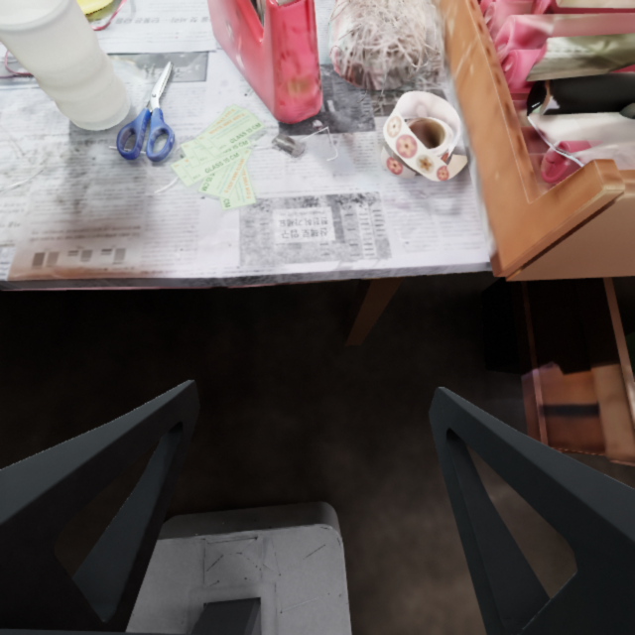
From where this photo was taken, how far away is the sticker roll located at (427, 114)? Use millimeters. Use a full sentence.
The sticker roll located at (427, 114) sits 348 mm from the camera.

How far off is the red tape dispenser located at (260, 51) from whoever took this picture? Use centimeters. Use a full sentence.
From the viewpoint of this photo, the red tape dispenser located at (260, 51) is 31.6 cm away.

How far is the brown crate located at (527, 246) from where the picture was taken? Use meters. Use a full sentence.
From the lens, the brown crate located at (527, 246) is about 0.243 m away.

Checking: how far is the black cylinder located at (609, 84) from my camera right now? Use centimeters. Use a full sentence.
The z-distance from the camera to the black cylinder located at (609, 84) is 28.0 cm.

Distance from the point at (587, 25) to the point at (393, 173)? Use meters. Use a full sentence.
As the crow flies, the point at (393, 173) to the point at (587, 25) is 0.223 m.

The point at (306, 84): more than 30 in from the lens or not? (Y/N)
N

